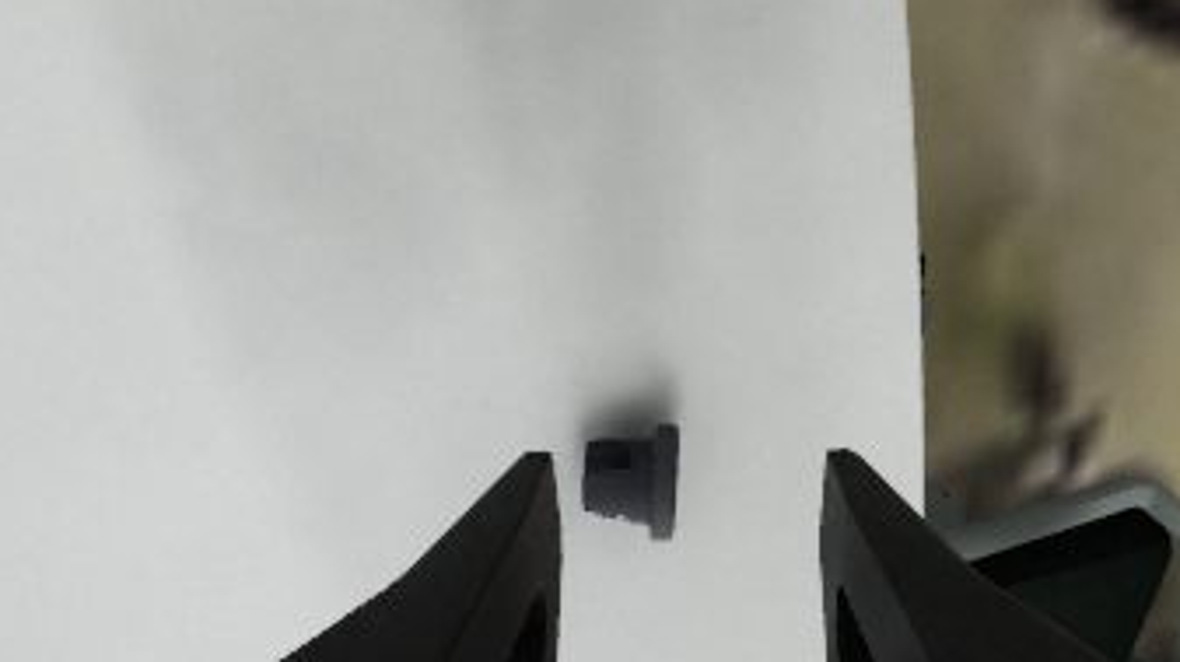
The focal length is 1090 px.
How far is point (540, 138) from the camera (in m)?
0.147
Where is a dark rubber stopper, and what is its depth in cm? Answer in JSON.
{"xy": [635, 495], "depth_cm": 16.3}
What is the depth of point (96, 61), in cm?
12.2
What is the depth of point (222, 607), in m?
0.166
